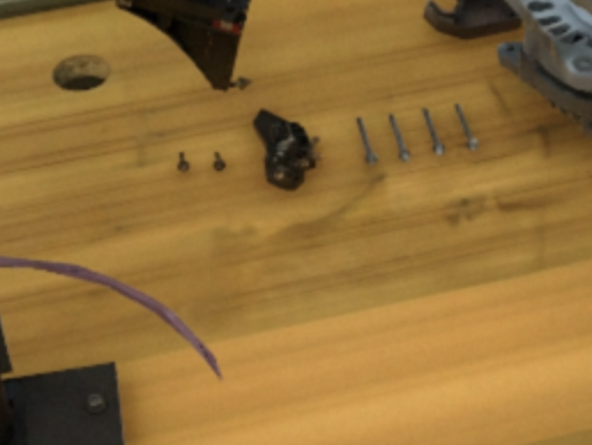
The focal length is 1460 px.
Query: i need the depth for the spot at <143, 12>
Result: I'd say 1.153 metres.
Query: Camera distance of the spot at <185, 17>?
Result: Around 1.132 metres.
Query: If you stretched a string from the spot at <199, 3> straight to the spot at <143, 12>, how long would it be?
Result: I get 0.058 metres.
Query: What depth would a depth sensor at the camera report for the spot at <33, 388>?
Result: Around 1.015 metres.
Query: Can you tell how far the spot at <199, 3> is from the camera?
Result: 1.117 metres from the camera.
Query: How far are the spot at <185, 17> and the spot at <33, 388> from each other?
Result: That's roughly 0.312 metres.
